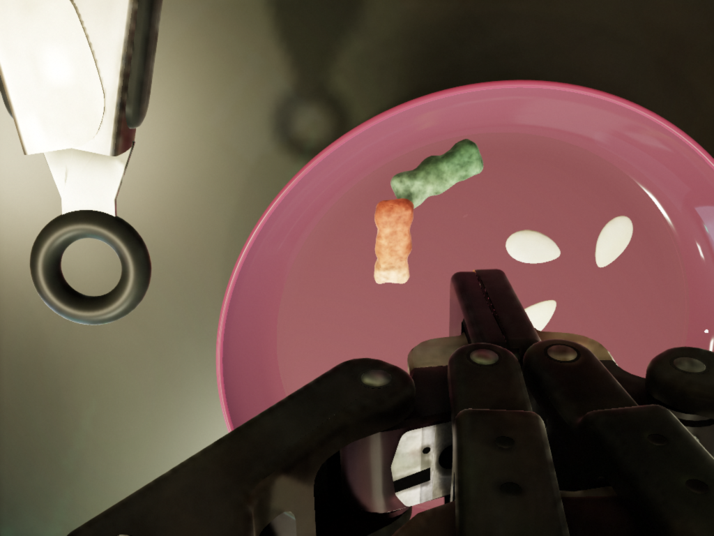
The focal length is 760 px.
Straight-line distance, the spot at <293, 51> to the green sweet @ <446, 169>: sixty millimetres.
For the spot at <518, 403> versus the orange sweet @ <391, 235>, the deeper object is the orange sweet @ <391, 235>.
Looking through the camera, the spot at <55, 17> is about one hundred thirty millimetres away.
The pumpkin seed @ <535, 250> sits two hundred fifty-seven millimetres from the camera.
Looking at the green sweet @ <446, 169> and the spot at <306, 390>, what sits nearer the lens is the spot at <306, 390>.
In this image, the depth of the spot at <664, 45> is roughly two hundred forty-two millimetres.
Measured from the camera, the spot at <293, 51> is two hundred thirty-seven millimetres away.
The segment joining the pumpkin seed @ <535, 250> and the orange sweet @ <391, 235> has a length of fifty-one millimetres.
